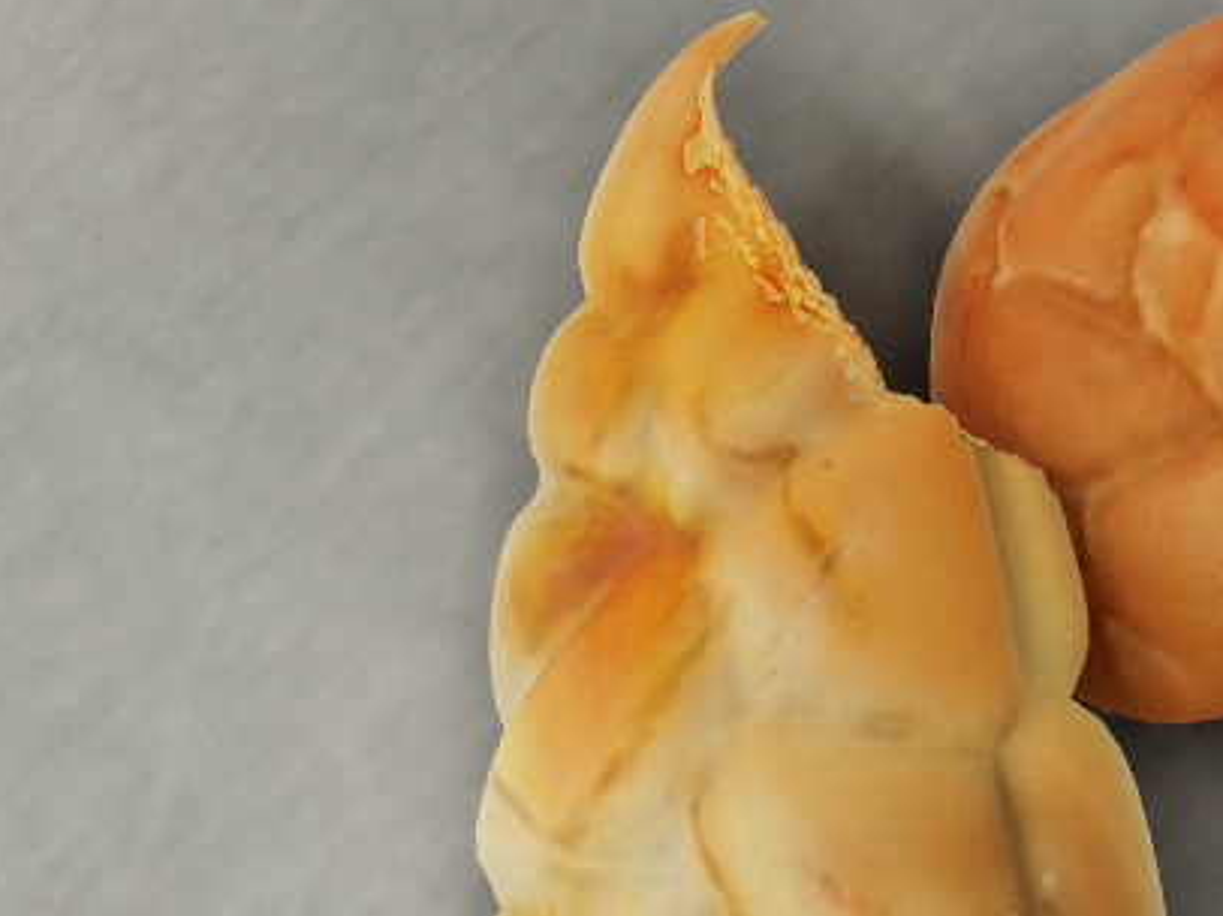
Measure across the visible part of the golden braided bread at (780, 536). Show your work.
Actual span ≈ 6.3 cm
Edges: (506, 536), (1069, 536)
Span in the image = 1069 − 506 = 563 px
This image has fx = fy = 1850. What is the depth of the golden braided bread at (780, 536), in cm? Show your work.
Depth = focal length × actual span / span in the image = 1850 × 6.3 / 563 = 20.7 cm
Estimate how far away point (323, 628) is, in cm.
24.1
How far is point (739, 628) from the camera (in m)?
0.19
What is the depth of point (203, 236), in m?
0.26
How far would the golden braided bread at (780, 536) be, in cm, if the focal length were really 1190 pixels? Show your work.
Depth = focal length × actual span / span in the image = 1190 × 6.3 / 563 = 13.3 cm
